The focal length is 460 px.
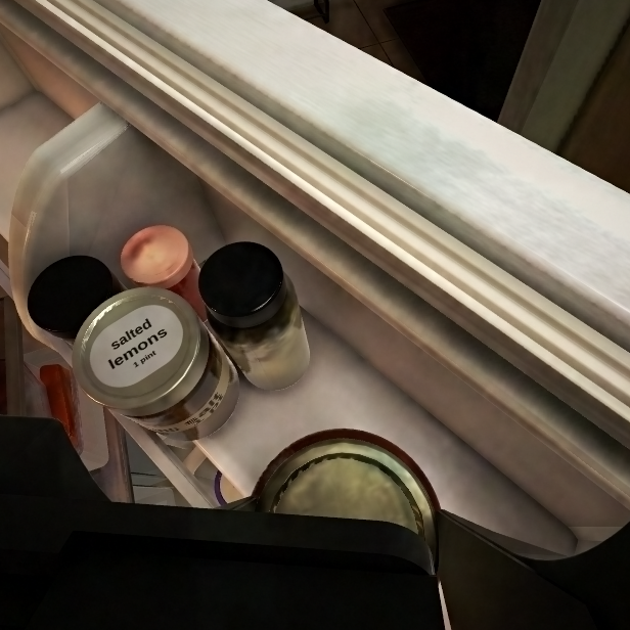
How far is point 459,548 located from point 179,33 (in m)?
0.207

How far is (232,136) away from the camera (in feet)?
0.560

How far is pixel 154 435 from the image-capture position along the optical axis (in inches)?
11.33

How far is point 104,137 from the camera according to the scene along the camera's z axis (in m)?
0.238

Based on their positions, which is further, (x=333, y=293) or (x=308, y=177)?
(x=333, y=293)

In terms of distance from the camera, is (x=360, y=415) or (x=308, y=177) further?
(x=360, y=415)

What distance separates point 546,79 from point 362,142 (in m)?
1.005

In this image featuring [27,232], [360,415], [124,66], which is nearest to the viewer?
[124,66]

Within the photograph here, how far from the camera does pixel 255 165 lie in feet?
0.564

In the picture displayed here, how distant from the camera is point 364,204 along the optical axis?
0.155 meters

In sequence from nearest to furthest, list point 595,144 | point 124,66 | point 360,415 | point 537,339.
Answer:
1. point 537,339
2. point 124,66
3. point 360,415
4. point 595,144

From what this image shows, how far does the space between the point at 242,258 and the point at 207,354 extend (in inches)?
2.20

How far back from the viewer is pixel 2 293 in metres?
0.733

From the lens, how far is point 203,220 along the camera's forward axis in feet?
1.095

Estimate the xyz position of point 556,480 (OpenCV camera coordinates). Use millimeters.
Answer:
(123, 84, 233)

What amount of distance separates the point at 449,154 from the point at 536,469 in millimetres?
180

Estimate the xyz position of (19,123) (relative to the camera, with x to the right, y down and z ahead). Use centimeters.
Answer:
(-28.9, -18.8, 45.0)

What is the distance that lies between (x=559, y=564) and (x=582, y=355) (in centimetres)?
7.3

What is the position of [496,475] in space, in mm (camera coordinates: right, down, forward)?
(113, 100, 285)

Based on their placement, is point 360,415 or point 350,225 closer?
point 350,225

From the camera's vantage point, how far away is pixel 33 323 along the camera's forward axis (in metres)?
0.297

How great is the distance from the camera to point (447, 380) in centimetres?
24.2

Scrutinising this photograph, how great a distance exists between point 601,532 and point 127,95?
0.332 metres
